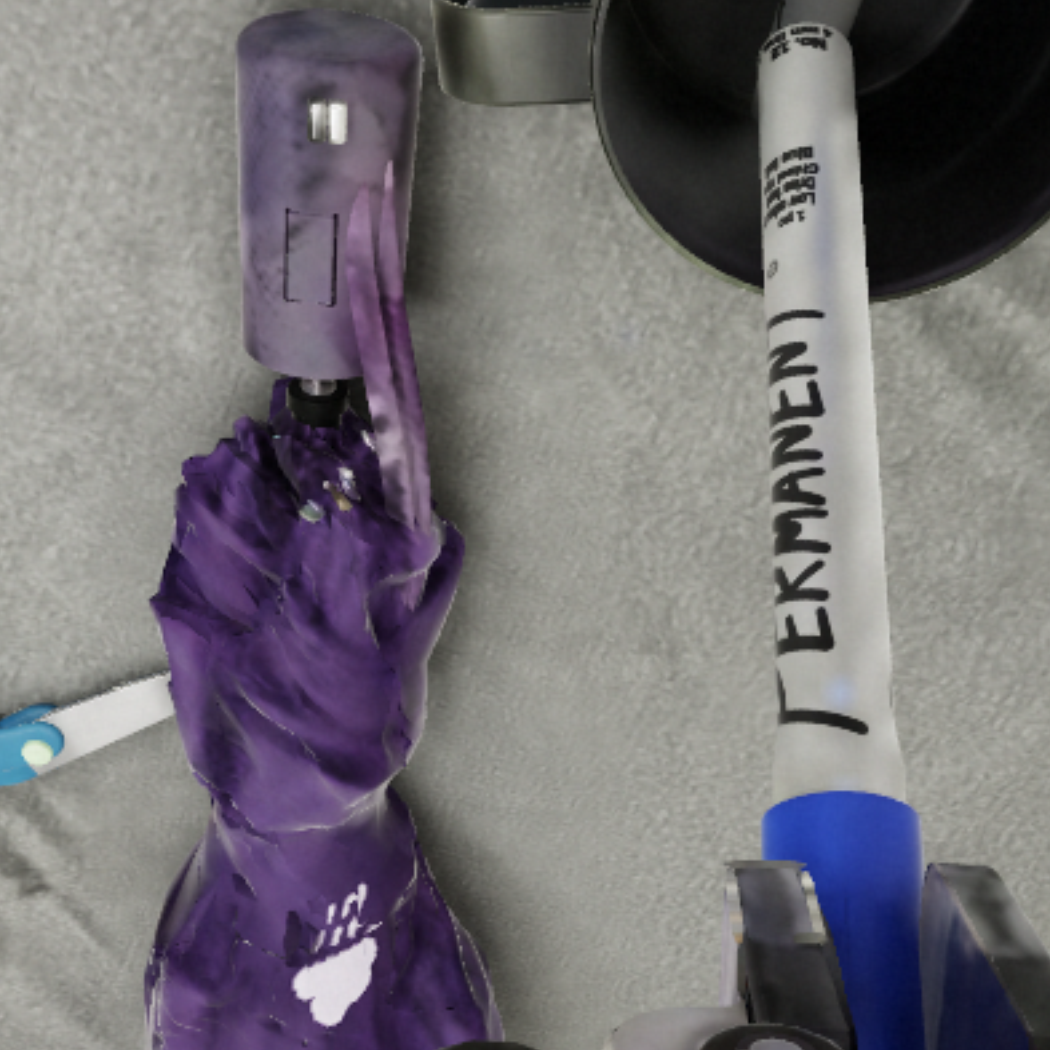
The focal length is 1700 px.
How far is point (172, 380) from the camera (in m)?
0.430
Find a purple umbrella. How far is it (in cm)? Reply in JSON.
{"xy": [292, 1024], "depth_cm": 47.6}
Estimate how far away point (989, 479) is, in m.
0.445
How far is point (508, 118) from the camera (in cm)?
38.8
